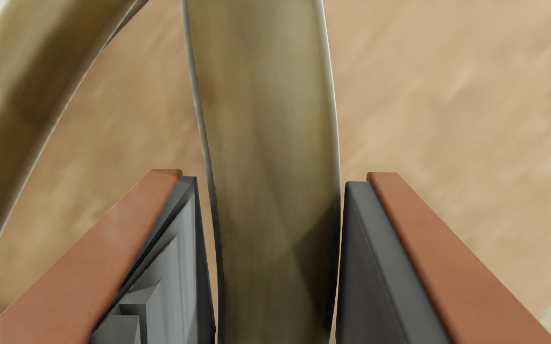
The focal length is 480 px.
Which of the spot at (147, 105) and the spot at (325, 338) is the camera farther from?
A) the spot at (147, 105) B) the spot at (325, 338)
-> A)
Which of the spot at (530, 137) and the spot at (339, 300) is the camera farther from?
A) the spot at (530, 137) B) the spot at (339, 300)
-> A)
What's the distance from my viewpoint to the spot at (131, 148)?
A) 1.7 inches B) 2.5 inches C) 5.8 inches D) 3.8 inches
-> C)
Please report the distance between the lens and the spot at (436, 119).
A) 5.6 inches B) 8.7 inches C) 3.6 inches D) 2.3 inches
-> A)
